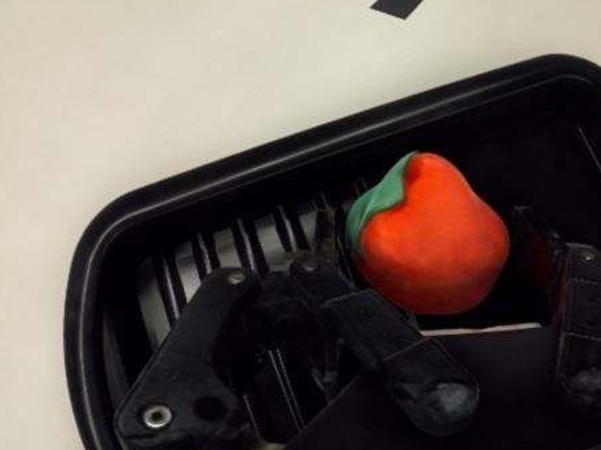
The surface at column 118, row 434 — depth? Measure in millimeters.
72 mm
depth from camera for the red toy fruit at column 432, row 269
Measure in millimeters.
131 mm
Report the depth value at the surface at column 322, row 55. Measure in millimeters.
206 mm
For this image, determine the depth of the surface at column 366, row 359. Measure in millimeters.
85 mm
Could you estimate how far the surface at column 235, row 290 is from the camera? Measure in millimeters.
111 mm
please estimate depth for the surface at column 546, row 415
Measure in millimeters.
71 mm
